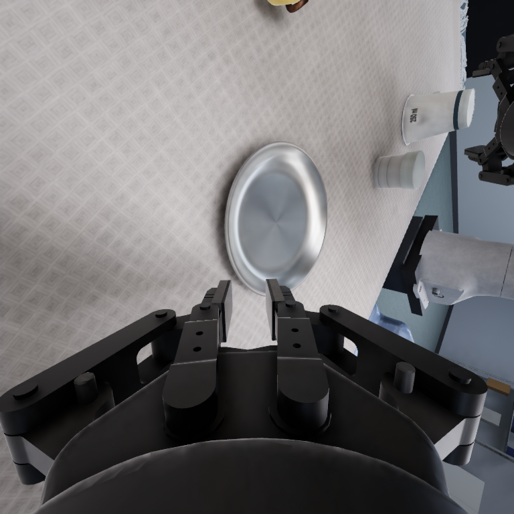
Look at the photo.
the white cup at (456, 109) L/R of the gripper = right
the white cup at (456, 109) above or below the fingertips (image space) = above
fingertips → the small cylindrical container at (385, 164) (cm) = 31.8
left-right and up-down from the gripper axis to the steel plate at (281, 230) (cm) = right by 3.3, up by 2.7
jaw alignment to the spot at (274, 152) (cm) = right by 2.3, up by 9.7
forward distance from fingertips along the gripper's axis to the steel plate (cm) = 10.3
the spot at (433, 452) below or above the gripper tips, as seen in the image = below
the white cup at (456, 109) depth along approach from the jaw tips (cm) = 25.2
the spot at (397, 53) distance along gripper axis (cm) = 27.2
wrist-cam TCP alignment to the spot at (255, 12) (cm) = right by 0.6, up by 19.7
